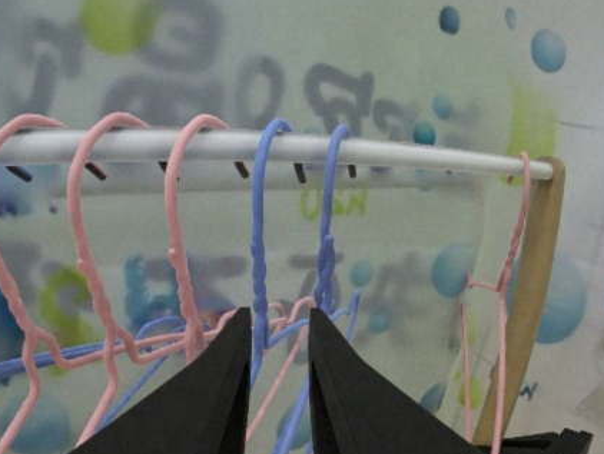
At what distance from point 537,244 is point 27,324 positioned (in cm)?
32.2

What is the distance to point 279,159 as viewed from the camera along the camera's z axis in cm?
16.0

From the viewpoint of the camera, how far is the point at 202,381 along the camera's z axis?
0.068 metres

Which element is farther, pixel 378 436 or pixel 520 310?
pixel 520 310

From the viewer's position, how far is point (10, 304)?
114mm

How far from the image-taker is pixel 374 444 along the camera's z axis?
0.169 feet

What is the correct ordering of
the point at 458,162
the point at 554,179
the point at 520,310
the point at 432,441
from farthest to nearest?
the point at 520,310 > the point at 554,179 > the point at 458,162 > the point at 432,441

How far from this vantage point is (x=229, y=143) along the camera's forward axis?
146 millimetres

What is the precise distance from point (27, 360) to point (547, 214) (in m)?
0.328

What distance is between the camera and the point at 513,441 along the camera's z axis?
0.300 meters

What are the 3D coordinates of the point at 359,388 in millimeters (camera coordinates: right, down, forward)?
(10, 28, 68)

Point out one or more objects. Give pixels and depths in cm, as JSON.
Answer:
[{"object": "pink hanger", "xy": [10, 126], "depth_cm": 10.5}]

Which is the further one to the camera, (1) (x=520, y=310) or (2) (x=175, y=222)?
(1) (x=520, y=310)

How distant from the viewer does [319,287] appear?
18.1 cm

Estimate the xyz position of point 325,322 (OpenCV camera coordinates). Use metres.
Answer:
(0.006, 0.023, 0.100)

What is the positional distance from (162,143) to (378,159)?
0.312 ft

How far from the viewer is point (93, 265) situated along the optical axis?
4.91 inches
